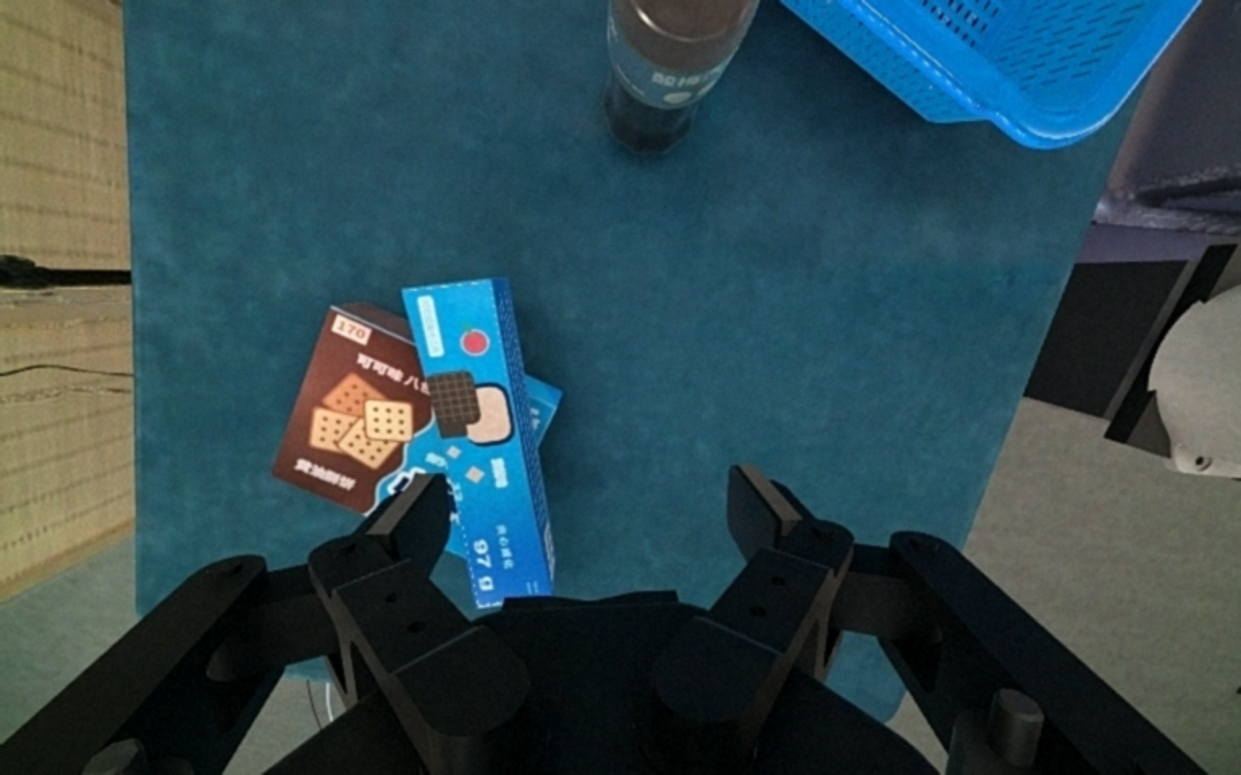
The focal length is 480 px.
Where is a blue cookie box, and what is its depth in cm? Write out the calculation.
Position in the image: (482, 346)
Edges: (442, 448), (534, 430)
Size in pixels = sqrt((534 - 442)^2 + (448 - 430)^2) = 94 px
Real size: about 5.9 cm
Depth = focal length * real size / size in pixels = 480 * 5.9 / 94 = 30.1 cm
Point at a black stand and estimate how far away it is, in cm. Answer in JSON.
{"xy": [42, 276], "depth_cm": 54.8}
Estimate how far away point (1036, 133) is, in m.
0.257
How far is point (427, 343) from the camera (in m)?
0.280
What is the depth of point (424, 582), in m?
0.079
